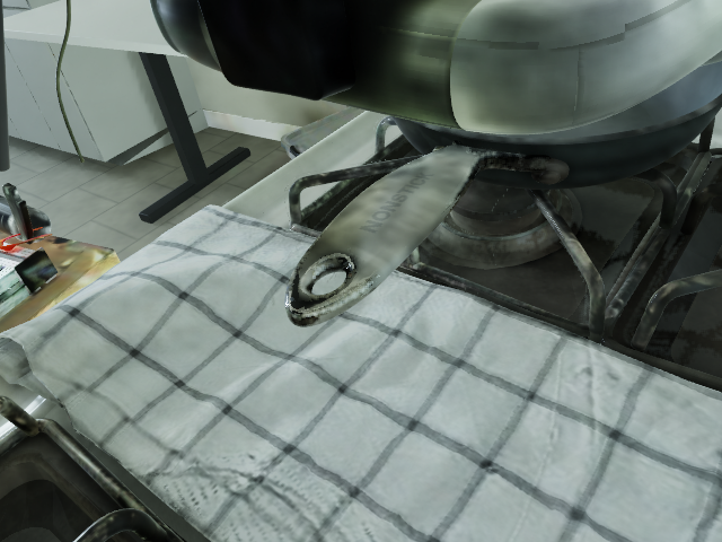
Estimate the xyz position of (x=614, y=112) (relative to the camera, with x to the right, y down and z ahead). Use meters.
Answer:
(0.030, -0.019, 0.067)

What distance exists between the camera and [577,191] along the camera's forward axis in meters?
0.42

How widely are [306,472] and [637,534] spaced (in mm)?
127

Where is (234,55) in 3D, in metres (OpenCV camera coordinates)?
(-0.017, -0.030, 0.080)

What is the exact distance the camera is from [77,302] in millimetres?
311

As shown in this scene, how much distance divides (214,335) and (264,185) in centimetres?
15.0

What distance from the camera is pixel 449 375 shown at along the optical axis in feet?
0.87

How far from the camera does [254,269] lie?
1.077 feet

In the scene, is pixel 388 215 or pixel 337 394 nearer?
pixel 388 215

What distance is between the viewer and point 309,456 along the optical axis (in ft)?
0.80

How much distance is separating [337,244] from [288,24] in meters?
0.10

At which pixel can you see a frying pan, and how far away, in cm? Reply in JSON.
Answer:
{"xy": [354, 245], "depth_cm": 16.6}

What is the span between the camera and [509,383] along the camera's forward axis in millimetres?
256

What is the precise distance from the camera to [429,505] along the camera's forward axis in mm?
219

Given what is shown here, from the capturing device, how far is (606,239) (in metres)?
0.37

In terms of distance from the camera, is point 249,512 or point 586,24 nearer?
point 586,24

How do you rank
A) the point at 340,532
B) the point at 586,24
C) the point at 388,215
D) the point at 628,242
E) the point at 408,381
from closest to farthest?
the point at 586,24
the point at 388,215
the point at 340,532
the point at 408,381
the point at 628,242

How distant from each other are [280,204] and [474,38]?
363 millimetres
